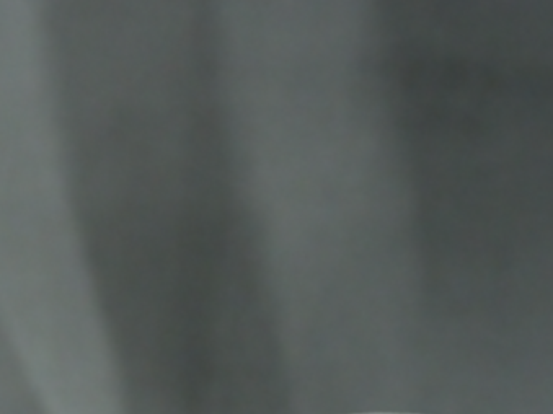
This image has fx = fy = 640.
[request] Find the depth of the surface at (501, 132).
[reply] approximately 7.6 cm
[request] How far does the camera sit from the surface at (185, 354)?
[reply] approximately 9.4 cm
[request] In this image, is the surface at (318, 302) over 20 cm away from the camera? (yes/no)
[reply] no
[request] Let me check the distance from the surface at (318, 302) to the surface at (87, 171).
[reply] approximately 3.7 cm
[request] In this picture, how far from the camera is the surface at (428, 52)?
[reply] approximately 7.4 cm
